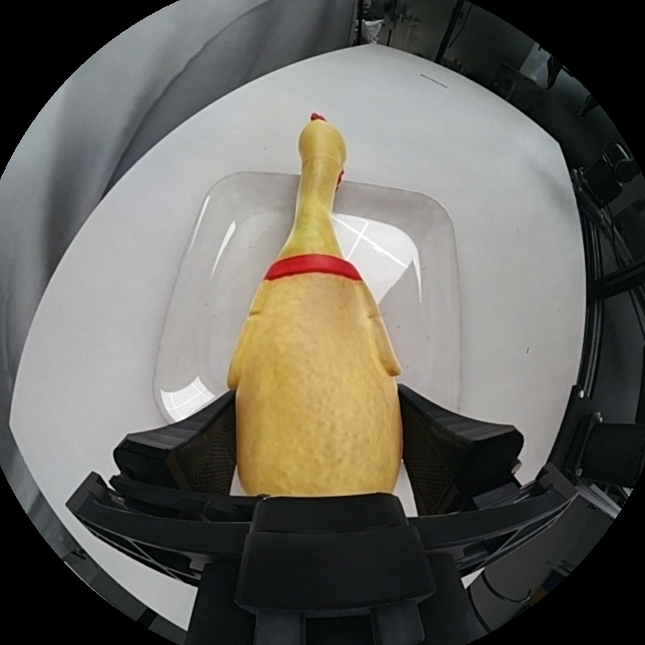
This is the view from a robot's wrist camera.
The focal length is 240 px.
Let me know the depth of point <244, 516>.
A) 7.5 cm
B) 3.6 cm
Answer: B
Depth order question: does point <188, 284> come after the yellow rubber chicken at <319, 365> going away from the camera?
A) No
B) Yes
Answer: B
distance point <424, 357> and the yellow rubber chicken at <319, 365>
A) 8.4 cm
B) 12.3 cm
Answer: B
does point <392, 477> exceed 19 cm in distance from the camera
A) No
B) Yes
Answer: A
